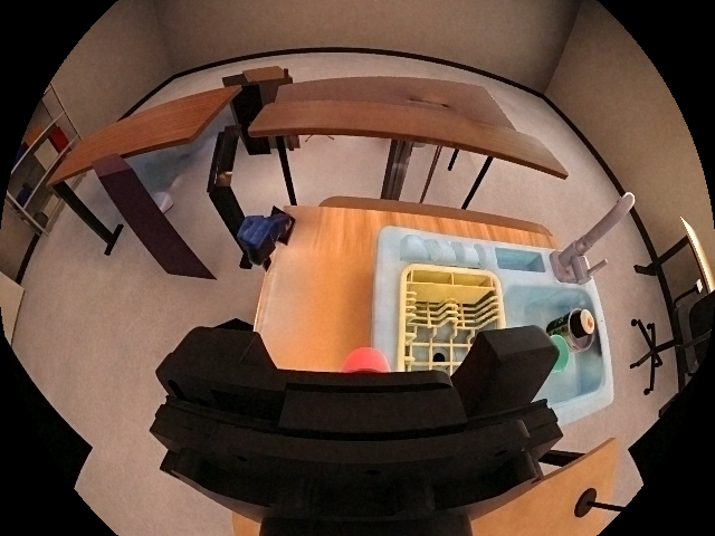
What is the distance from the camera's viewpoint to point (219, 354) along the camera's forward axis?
0.04m

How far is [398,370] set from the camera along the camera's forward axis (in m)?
0.22

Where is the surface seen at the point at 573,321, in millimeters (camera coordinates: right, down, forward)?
(308, 76, 253)

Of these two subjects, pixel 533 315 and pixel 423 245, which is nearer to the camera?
pixel 423 245

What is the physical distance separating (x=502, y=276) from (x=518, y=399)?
0.926ft

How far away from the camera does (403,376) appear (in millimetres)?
38

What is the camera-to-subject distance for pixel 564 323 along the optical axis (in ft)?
0.87

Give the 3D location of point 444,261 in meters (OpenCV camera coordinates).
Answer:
(0.104, -0.007, 0.285)

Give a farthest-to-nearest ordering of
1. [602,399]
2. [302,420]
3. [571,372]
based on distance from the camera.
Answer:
[571,372], [602,399], [302,420]

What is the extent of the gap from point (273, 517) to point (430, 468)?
0.04m

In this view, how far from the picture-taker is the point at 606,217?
0.20 m

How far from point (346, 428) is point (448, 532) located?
3.6 centimetres

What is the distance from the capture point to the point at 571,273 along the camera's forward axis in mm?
284

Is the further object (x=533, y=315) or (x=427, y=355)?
(x=533, y=315)

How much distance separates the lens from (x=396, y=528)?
0.089 ft

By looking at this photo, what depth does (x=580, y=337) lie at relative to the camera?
0.807ft
